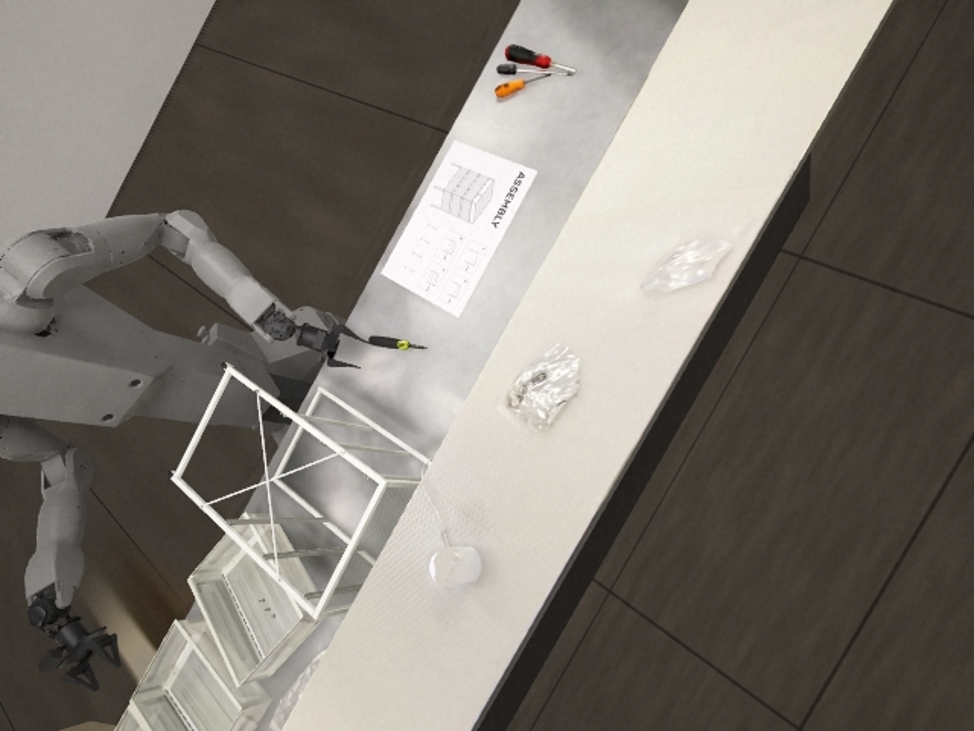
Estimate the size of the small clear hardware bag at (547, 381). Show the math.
Real span ≈ 14.7 cm
Endpoints: (519, 420), (571, 350)
Apparent span = √((571 − 519)² + (420 − 350)²) = 87 px
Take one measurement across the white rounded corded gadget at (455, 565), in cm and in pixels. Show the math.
Real span ≈ 6.1 cm
Endpoints: (455, 547), (455, 587)
Apparent span = 587 − 547 = 40 px
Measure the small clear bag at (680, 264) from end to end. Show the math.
Real span ≈ 13.5 cm
Endpoints: (645, 277), (731, 248)
Apparent span = √((731 − 645)² + (277 − 248)²) = 91 px
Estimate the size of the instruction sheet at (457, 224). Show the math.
Real span ≈ 40.7 cm
Endpoints: (419, 295), (496, 155)
Apparent span = √((496 − 419)² + (295 − 155)²) = 160 px
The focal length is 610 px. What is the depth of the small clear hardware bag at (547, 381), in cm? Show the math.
Distance from the camera = focal length × real span / apparent span = 610 × 14.7 / 87 = 103.1 cm
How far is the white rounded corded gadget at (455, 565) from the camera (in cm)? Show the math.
Distance from the camera = focal length × real span / apparent span = 610 × 6.1 / 40 = 93.0 cm
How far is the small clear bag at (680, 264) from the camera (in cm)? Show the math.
Distance from the camera = focal length × real span / apparent span = 610 × 13.5 / 91 = 90.5 cm
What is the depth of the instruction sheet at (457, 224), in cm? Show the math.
Distance from the camera = focal length × real span / apparent span = 610 × 40.7 / 160 = 155.2 cm
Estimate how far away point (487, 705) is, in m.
1.000
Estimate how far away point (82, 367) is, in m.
1.378
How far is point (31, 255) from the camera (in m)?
1.251
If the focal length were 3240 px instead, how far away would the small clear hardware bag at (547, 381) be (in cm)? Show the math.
Distance from the camera = focal length × real span / apparent span = 3240 × 14.7 / 87 = 547.4 cm
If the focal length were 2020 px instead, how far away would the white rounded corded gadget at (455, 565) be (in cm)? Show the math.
Distance from the camera = focal length × real span / apparent span = 2020 × 6.1 / 40 = 308.1 cm
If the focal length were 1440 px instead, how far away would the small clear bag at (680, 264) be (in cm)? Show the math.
Distance from the camera = focal length × real span / apparent span = 1440 × 13.5 / 91 = 213.6 cm
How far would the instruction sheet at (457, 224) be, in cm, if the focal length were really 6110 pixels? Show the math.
Distance from the camera = focal length × real span / apparent span = 6110 × 40.7 / 160 = 1554.2 cm
